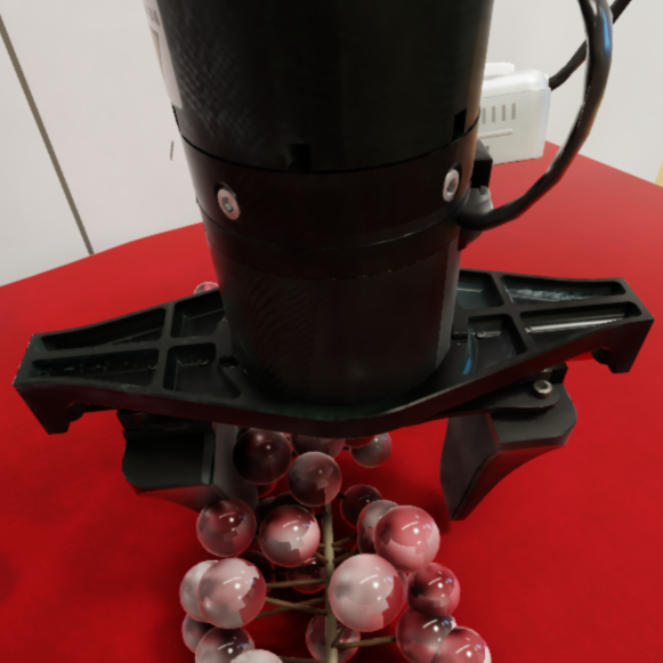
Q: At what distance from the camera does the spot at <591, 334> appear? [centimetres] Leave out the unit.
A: 13.9
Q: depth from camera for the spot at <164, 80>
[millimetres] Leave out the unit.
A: 101
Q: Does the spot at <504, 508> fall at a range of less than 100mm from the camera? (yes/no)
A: No
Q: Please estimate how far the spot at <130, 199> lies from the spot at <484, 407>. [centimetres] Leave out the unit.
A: 34.9
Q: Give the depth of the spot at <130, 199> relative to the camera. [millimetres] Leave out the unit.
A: 421
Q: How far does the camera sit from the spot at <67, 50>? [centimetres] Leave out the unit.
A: 36.7
